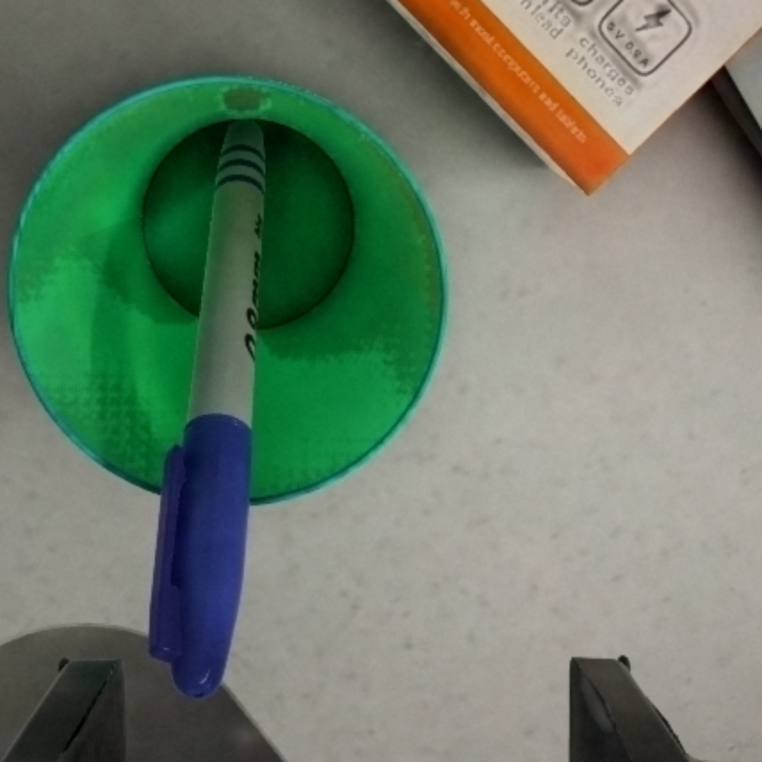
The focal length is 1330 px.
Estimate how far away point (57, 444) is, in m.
0.323
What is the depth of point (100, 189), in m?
0.273
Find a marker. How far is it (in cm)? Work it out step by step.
Position in the image: (232, 218)
Opposite edges: (205, 270), (259, 275)
Apparent span = √((259 - 205)² + (275 - 270)²) = 54 px
Real span ≈ 1.1 cm
Distance from the camera = focal length · real span / apparent span = 1330 · 1.1 / 54 = 27.1 cm
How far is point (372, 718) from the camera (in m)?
0.345
